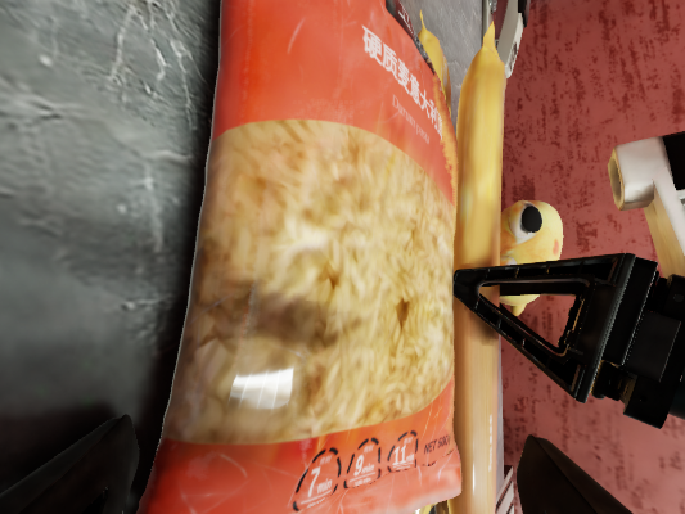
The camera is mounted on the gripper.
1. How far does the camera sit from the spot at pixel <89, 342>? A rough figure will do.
0.09 m.
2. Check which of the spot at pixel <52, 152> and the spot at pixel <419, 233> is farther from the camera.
The spot at pixel <419, 233>.
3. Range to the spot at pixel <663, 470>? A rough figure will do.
0.52 m.
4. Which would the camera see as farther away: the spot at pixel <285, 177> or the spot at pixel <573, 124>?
The spot at pixel <573, 124>.
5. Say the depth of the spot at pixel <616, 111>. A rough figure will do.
0.61 m.
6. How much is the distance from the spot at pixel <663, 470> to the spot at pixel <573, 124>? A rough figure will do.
0.46 m.
